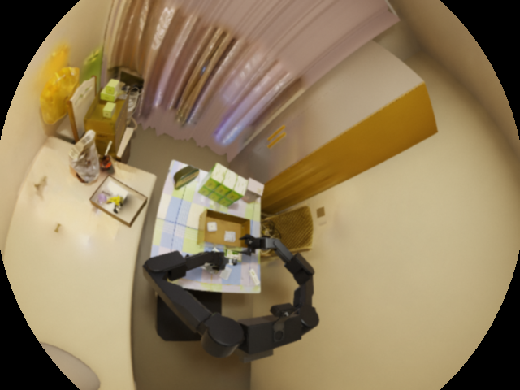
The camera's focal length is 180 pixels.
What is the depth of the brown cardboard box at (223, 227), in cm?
118.5
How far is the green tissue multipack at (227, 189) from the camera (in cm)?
121.3
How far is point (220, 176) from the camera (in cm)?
111.3
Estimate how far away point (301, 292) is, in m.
0.824
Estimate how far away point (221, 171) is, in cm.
113.0
